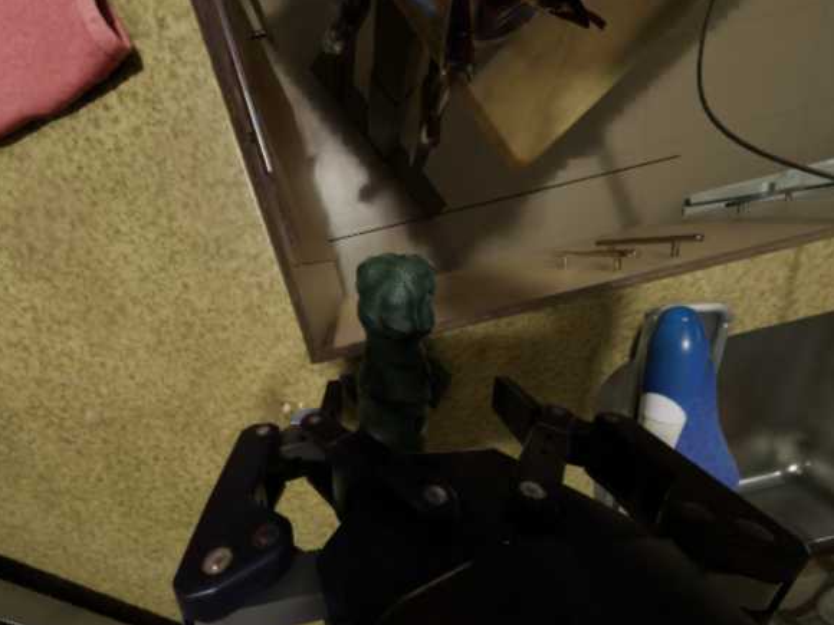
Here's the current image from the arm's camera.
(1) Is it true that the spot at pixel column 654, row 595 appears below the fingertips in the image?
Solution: yes
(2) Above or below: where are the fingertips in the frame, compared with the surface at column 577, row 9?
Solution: below
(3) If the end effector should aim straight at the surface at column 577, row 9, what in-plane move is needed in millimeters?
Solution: right 180 mm, then up 304 mm
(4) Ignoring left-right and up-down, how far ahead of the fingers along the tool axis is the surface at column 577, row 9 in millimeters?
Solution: 184 mm
